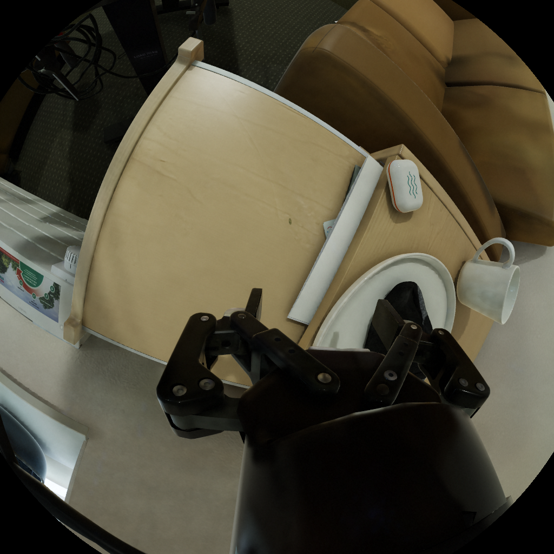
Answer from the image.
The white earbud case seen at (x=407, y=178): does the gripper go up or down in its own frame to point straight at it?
Shift up.
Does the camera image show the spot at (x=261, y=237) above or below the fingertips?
In the camera image, the spot at (x=261, y=237) is above the fingertips.
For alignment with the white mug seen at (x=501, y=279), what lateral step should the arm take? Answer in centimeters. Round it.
From here, 28 cm to the right.
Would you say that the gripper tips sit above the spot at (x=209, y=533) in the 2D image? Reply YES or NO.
YES.
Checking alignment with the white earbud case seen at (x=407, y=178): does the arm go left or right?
Right, that's it.
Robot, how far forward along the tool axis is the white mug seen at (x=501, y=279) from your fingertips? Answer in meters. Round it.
0.04 m in the pointing direction.
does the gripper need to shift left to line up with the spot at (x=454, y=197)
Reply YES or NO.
NO
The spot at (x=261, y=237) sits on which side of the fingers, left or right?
The spot at (x=261, y=237)? left.
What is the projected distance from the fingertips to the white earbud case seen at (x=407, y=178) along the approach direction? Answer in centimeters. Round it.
About 7 cm along the axis.
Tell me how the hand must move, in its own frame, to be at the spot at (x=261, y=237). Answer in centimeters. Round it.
It's 5 cm to the left, 3 cm up and 8 cm forward.
